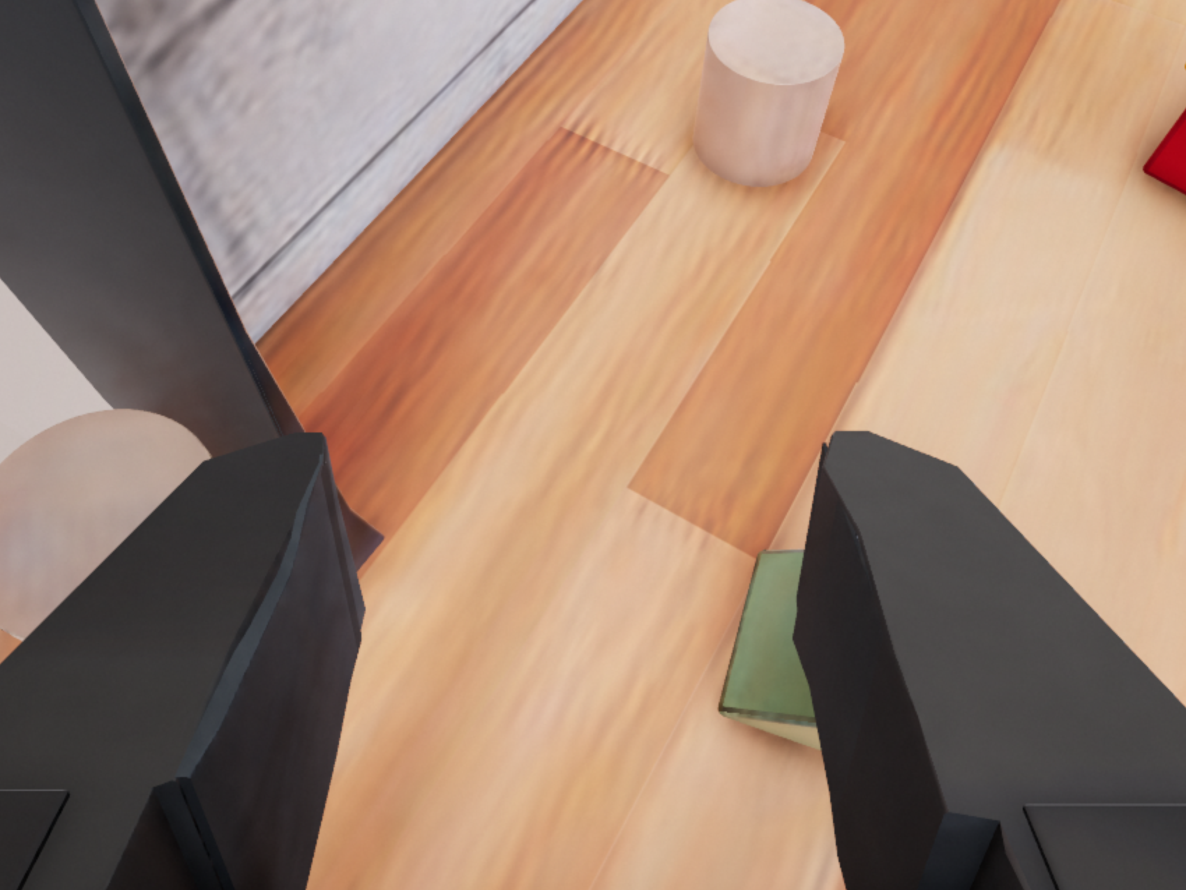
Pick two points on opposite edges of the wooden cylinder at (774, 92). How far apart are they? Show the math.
True size ≈ 2.8 cm
Endpoints: (701, 74), (827, 106)
Apparent size = √((827 − 701)² + (106 − 74)²) = 130 px
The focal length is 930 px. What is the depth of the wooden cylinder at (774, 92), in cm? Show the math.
Depth = focal length × true size ÷ apparent size = 930 × 2.8 ÷ 130 = 20.0 cm
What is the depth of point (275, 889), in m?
0.06
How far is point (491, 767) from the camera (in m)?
0.15
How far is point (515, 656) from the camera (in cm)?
15.6
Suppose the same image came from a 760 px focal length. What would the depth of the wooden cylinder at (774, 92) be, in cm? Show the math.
Depth = focal length × true size ÷ apparent size = 760 × 2.8 ÷ 130 = 16.4 cm
